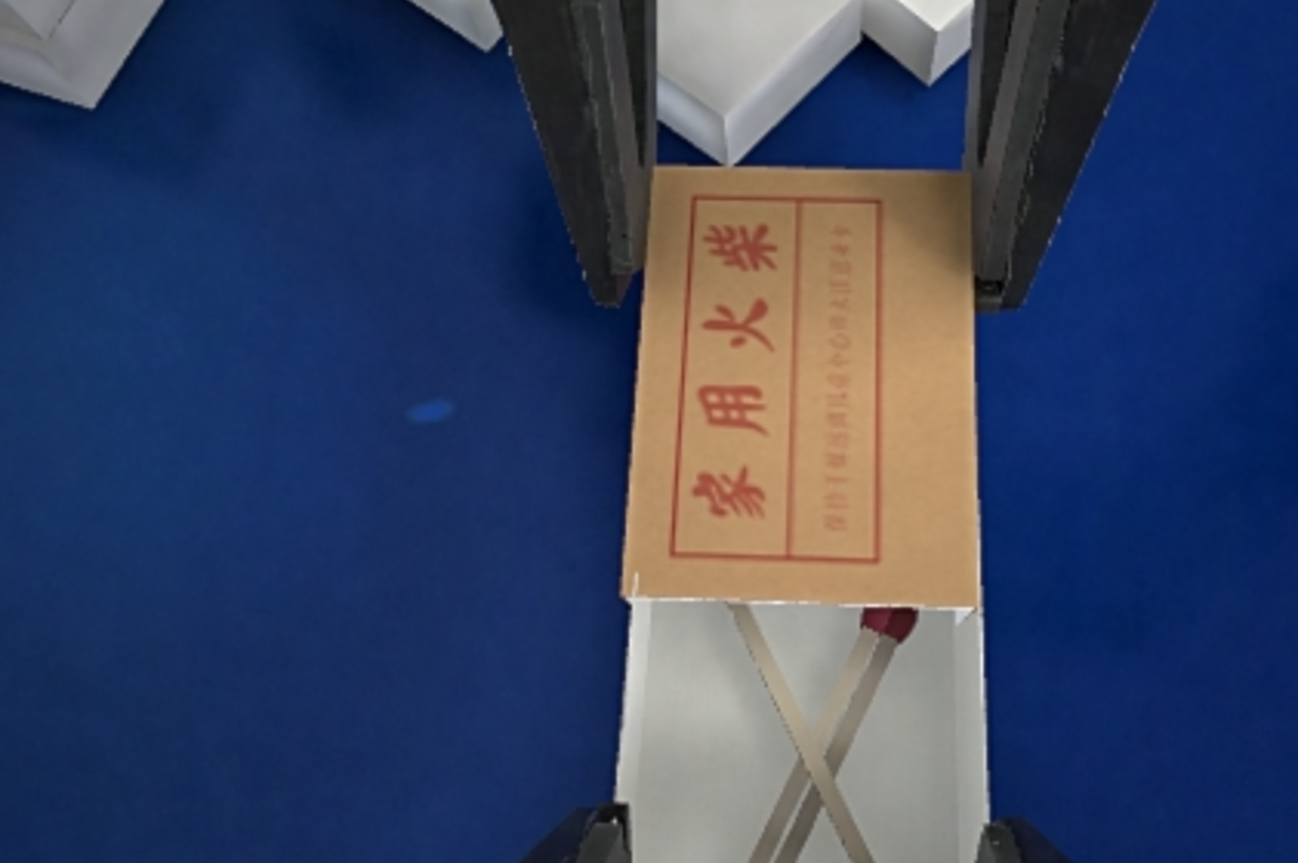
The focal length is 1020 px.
The tan matchbox at pixel (796,297) is roughly 0.036 metres across.
The tan matchbox at pixel (796,297) lies at roughly 0.111 metres from the camera.
